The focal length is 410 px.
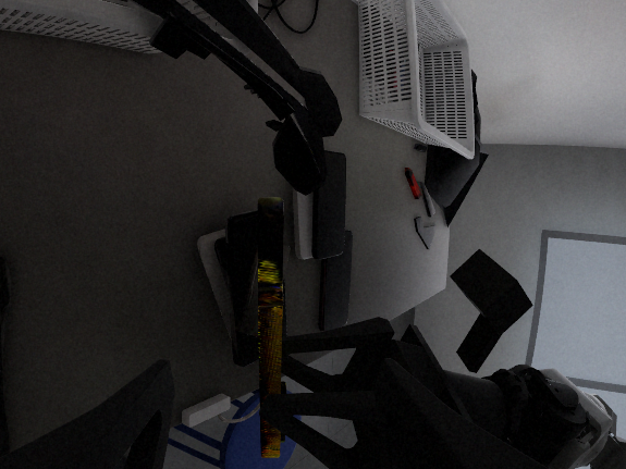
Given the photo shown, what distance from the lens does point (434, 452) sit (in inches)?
2.72

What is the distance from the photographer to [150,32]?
0.228m

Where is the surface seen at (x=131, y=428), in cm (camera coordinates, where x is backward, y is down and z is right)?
(-7.7, 4.2, -3.9)

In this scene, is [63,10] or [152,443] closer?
[152,443]

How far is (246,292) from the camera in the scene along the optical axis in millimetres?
414

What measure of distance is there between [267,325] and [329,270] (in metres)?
0.425

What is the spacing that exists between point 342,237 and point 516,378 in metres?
0.369

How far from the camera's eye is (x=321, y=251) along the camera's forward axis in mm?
552

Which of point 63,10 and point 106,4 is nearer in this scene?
point 63,10

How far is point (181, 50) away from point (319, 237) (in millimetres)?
337

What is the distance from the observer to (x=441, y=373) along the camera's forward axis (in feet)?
0.740

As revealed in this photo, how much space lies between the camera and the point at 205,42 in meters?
0.233

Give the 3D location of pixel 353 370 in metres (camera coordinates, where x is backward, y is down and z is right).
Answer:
(-0.252, 0.086, 0.026)

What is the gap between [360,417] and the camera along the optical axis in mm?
188

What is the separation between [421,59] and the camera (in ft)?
2.978

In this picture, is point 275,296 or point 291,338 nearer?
point 275,296

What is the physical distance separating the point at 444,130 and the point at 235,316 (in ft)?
2.335
